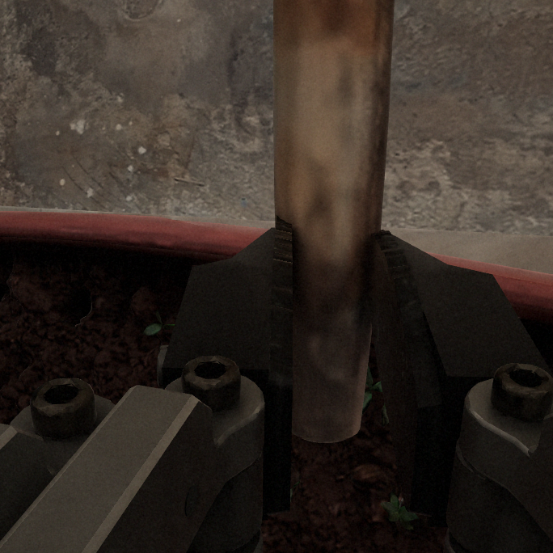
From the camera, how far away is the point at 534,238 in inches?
16.03

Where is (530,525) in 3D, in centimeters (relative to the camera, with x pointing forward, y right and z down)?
(7.1, 2.4, 2.4)

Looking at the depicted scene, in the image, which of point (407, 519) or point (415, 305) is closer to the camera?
point (415, 305)

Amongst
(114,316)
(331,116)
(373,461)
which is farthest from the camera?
(114,316)

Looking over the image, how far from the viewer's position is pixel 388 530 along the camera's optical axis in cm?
31.2

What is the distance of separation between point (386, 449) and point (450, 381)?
24.8 centimetres

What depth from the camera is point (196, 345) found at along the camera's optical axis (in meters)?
0.08

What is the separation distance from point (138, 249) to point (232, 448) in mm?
298

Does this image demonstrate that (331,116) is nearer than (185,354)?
No

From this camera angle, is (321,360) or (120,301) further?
(120,301)

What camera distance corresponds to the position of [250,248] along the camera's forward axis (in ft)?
0.37

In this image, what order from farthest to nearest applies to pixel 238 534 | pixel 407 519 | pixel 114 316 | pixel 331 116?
pixel 114 316, pixel 407 519, pixel 331 116, pixel 238 534

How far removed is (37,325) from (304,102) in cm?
30.5

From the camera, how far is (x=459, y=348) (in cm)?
8.1

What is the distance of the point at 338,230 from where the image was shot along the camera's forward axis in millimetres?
121

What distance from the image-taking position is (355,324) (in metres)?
0.13

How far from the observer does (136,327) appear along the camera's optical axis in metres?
0.38

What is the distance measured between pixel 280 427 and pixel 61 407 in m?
0.03

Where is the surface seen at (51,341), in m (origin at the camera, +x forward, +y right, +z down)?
(0.387, -0.118, 0.034)

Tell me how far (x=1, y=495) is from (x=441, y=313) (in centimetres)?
5.5

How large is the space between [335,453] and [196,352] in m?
0.26

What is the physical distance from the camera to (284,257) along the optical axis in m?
0.10

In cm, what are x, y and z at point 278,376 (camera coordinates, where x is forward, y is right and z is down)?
(7.7, 0.0, 1.0)
